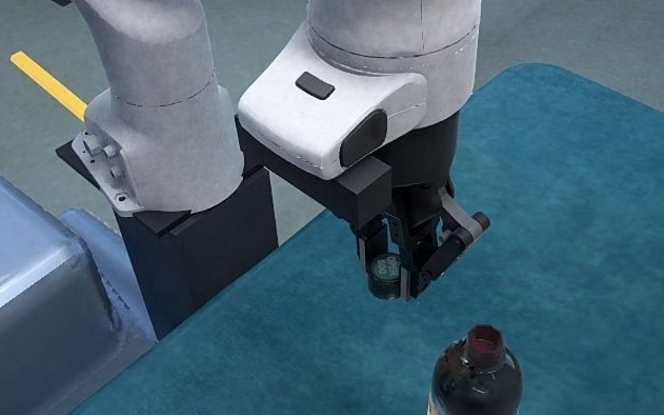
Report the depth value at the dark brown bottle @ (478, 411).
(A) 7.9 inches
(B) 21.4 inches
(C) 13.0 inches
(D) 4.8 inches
(B)
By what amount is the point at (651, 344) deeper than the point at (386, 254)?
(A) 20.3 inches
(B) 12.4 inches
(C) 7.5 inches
(C)
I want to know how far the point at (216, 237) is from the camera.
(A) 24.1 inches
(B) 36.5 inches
(B)
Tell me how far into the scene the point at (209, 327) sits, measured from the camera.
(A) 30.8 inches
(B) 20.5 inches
(A)
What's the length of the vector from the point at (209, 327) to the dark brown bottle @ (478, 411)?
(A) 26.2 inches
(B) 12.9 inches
(B)
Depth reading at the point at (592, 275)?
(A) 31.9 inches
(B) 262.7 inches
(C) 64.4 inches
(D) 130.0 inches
(A)
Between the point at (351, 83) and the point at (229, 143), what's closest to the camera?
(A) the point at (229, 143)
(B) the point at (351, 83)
(B)
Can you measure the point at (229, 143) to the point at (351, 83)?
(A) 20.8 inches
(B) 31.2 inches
(A)
